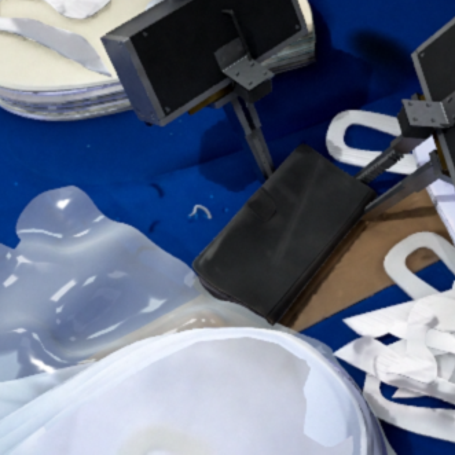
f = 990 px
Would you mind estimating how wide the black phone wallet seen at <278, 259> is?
around 8.3 cm
